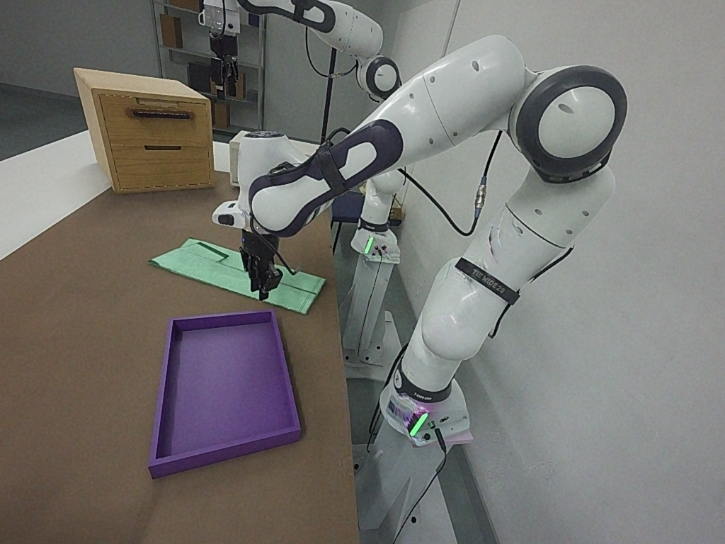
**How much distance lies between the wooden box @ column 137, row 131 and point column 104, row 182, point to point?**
approx. 269 mm

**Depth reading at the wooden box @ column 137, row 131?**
approx. 1049 mm

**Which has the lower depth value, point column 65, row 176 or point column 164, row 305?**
point column 164, row 305

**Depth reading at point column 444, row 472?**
approx. 1303 mm

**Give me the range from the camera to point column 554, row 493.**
approx. 885 mm

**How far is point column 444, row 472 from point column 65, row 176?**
approx. 1833 mm

